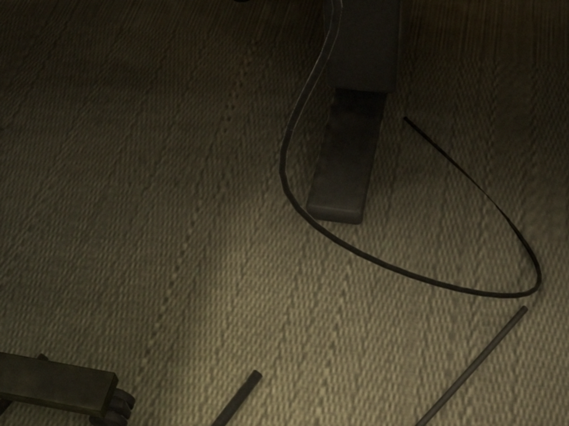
Question: The black cable @ (335,27) or pixel (160,58): which one is farther away from the camera? Reply in plain English.
Answer: I think pixel (160,58).

Question: Depth to pixel (79,108), please. Reply in plain English.
Answer: Roughly 4.8 feet.

Question: What's the length of the vector from pixel (265,265) to the black cable @ (335,27)? Reply in plain English.
Answer: Straight line: 2.1 feet.

Question: What's the depth of pixel (250,74) in this frame? Reply in plain English.
Answer: Around 4.8 feet.

